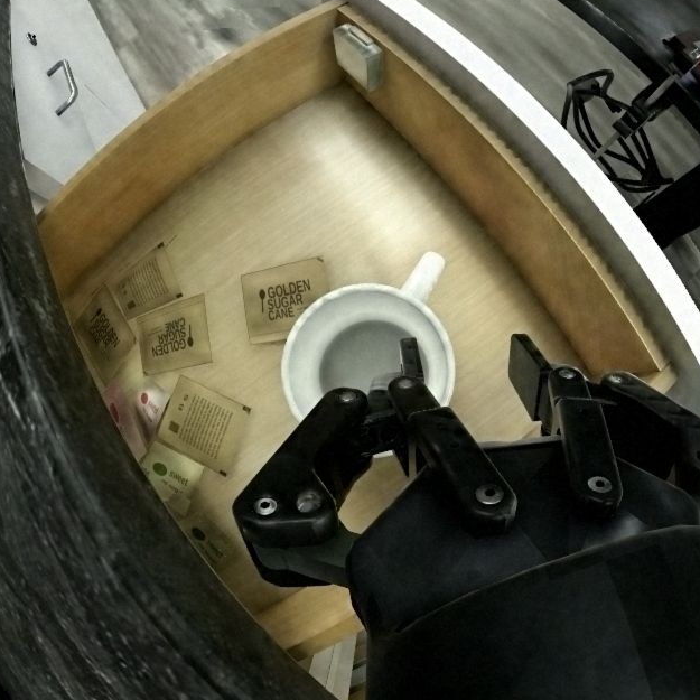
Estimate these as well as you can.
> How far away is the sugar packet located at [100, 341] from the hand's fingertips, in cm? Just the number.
27.9
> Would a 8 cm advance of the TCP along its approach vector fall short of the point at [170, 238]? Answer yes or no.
yes
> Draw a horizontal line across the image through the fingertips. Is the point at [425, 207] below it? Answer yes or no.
no
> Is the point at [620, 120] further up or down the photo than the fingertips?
up
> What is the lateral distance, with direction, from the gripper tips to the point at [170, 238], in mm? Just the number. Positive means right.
-202
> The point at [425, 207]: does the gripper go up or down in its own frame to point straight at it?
up
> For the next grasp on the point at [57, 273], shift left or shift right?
left
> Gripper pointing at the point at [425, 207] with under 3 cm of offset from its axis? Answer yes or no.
no
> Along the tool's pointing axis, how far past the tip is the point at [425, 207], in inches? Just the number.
5.4
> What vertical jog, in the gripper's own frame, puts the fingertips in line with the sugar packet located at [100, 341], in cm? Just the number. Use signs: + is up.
-3.2
